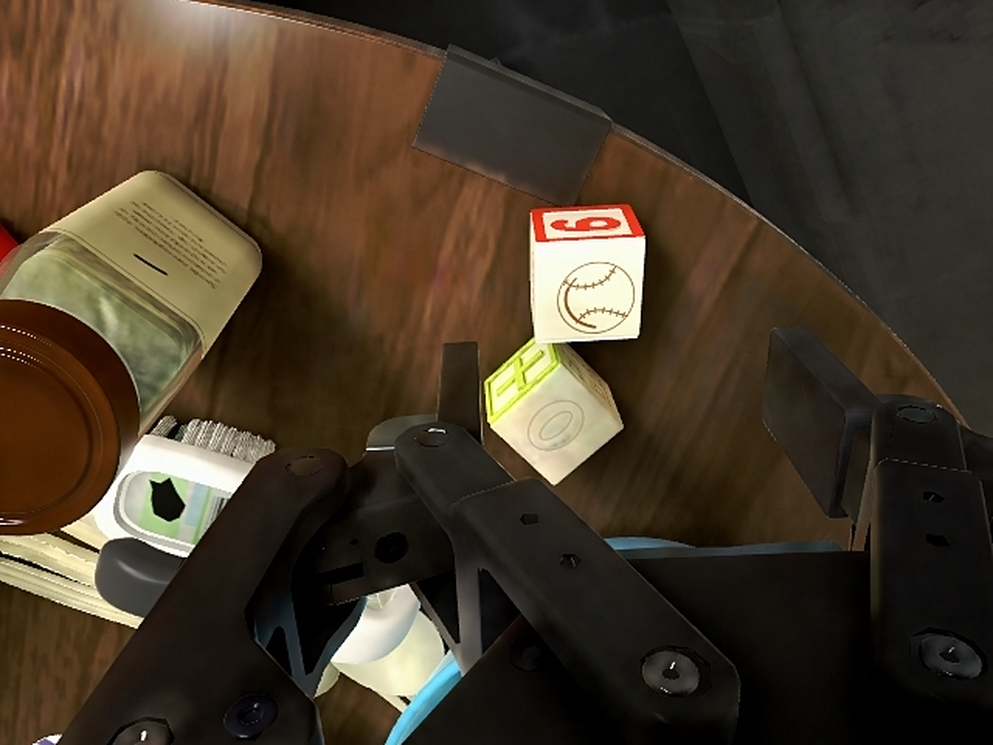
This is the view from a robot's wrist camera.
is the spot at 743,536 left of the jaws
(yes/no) no
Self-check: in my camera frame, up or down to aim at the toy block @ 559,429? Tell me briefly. Down.
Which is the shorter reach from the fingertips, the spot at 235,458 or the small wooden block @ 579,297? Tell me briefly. The small wooden block @ 579,297 is the nearer one.
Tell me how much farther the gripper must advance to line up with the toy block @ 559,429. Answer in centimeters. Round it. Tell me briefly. That'd be 5 cm.
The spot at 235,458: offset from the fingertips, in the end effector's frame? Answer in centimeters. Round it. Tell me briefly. It's 10 cm left, 6 cm down and 6 cm forward.
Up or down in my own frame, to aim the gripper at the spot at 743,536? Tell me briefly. It's down.
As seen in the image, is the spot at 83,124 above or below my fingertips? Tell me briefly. The spot at 83,124 appears above the fingertips in the image.
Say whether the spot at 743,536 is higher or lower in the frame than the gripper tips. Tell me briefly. The spot at 743,536 is lower in the frame.
